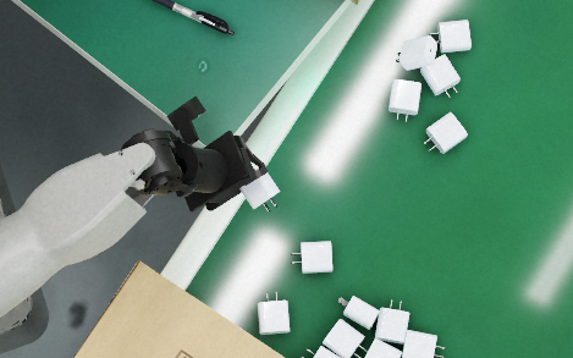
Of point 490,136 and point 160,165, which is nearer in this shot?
point 160,165

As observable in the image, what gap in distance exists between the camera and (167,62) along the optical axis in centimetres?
234.9

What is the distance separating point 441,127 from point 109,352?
22.17 inches

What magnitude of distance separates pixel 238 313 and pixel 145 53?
0.39m

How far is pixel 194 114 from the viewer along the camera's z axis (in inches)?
86.64

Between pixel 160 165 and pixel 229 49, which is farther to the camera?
pixel 229 49

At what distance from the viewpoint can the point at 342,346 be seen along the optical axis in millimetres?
2302

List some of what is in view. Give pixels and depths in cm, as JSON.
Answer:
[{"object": "white charger plug", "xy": [268, 187], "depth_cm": 224.4}]

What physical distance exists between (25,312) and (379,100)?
763mm

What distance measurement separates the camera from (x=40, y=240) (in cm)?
204.9

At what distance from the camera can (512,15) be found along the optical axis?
2.43 meters

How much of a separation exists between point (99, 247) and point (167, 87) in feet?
1.09

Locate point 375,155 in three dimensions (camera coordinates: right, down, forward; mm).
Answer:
(128, -33, 2388)

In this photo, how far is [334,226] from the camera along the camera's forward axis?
236.6 centimetres

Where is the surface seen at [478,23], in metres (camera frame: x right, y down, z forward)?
(0.279, -0.226, 2.429)

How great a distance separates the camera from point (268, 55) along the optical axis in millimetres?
2349

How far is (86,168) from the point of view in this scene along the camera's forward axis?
80.91 inches

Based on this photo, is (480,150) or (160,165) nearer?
(160,165)
